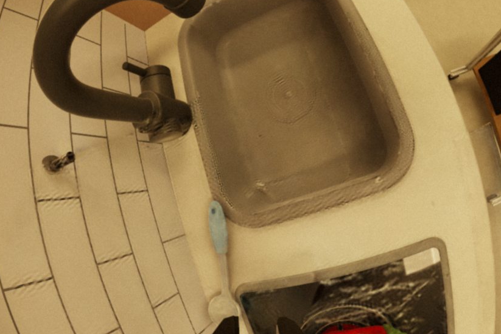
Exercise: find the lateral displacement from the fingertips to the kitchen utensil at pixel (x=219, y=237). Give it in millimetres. left 34 mm
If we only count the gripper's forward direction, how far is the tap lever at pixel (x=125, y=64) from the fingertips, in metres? 0.025 m
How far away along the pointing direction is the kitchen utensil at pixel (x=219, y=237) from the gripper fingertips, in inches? 2.6 in
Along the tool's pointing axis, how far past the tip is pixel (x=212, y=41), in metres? 0.121 m
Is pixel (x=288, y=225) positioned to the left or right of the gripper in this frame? right
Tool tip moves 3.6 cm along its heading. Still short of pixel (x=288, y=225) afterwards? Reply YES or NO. YES
